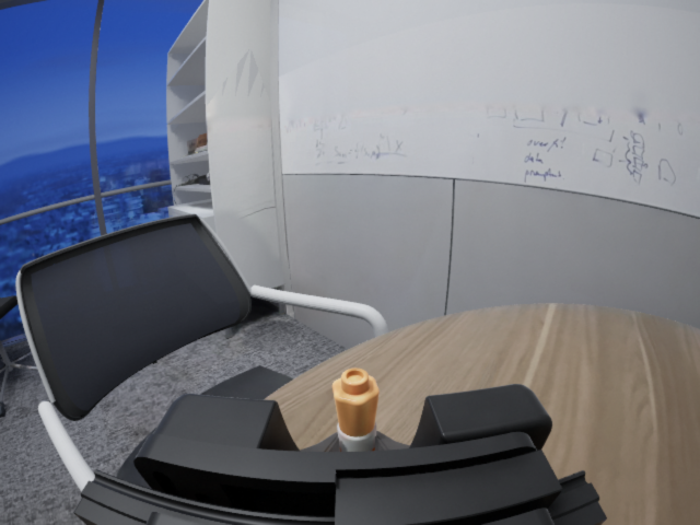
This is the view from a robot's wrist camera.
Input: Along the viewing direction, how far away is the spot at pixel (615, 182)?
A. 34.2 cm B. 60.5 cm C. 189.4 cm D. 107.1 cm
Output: B.
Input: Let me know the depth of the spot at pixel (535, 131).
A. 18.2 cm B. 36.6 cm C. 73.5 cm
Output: C.
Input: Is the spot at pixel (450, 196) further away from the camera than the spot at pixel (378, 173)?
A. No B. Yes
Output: A.
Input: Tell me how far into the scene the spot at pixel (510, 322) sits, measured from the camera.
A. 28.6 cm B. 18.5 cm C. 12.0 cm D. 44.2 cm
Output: D.
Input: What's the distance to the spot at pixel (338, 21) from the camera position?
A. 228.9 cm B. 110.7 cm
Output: B.
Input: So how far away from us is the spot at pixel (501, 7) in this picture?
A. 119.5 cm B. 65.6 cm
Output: B.
